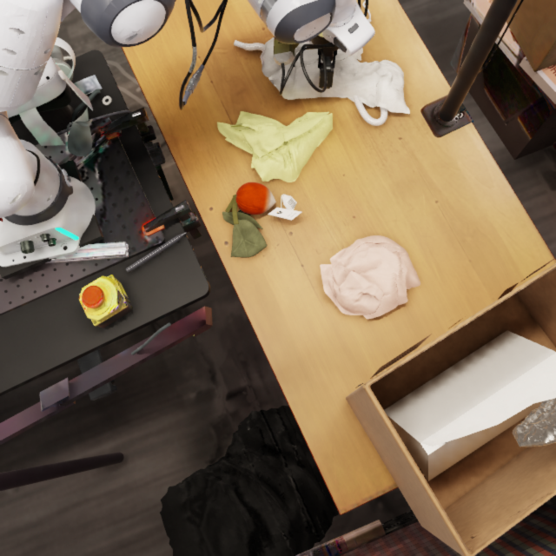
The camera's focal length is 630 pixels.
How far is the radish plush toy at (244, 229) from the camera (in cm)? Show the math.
Actual size ≈ 15.1 cm
Opposite edges: (239, 257), (254, 182)
Size in pixels = √((254 - 239)² + (257 - 182)²) = 76 px
Depth = focal length · actual size / size in pixels = 630 · 15.1 / 76 = 125.2 cm
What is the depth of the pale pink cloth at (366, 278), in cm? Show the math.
Actual size ≈ 18.0 cm
Opposite edges: (329, 297), (409, 257)
Size in pixels = √((409 - 329)² + (297 - 257)²) = 89 px
Depth = focal length · actual size / size in pixels = 630 · 18.0 / 89 = 127.4 cm
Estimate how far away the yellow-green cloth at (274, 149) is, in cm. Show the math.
Actual size ≈ 12.9 cm
Opposite edges: (274, 178), (275, 119)
Size in pixels = √((275 - 274)² + (178 - 119)²) = 59 px
Depth = focal length · actual size / size in pixels = 630 · 12.9 / 59 = 137.7 cm
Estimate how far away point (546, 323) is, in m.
1.180
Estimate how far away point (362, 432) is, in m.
1.186
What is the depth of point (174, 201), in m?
2.214
